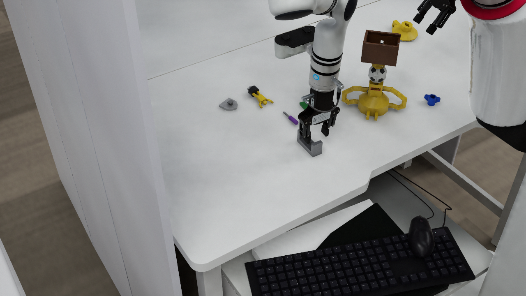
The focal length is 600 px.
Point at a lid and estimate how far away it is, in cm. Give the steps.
Location: (409, 31)
Edges: (391, 29), (417, 32)
Apparent size = sqrt((417 - 391)**2 + (32 - 29)**2) = 26 px
Actual size ~ 7.2 cm
Depth = focal length * actual size / apparent size = 600 * 7.2 / 26 = 166.2 cm
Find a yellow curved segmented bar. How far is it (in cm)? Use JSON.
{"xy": [347, 102], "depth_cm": 146.1}
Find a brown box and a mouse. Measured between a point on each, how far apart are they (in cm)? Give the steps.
Brown box: pixel (373, 45), depth ~ 132.0 cm
Mouse: pixel (424, 233), depth ~ 122.5 cm
Offset in the image plane ~ 40.7 cm
Depth offset = 132.0 - 122.5 = 9.5 cm
Distance = sqrt(offset in the image plane**2 + depth offset**2) = sqrt(40.7**2 + 9.5**2) = 41.8 cm
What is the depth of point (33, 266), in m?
2.044
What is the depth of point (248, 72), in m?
1.581
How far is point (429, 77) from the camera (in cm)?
155.8
